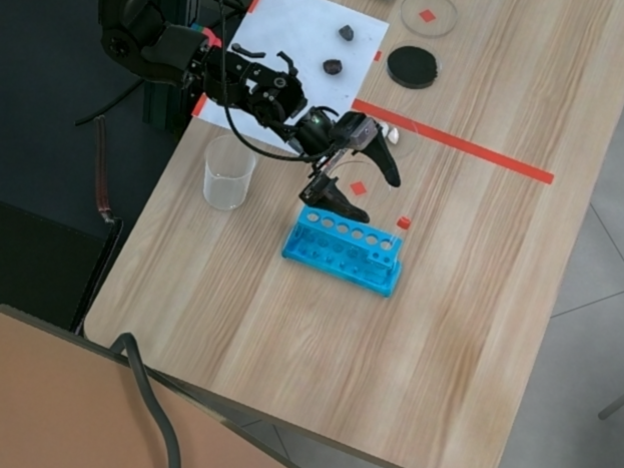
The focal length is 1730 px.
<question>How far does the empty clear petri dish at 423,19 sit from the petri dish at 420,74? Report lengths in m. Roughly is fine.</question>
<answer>0.1</answer>
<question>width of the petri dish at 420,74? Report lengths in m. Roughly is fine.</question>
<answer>0.1</answer>
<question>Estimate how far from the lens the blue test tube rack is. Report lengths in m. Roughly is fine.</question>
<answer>2.5</answer>
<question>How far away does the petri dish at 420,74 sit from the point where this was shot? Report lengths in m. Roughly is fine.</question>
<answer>2.7</answer>
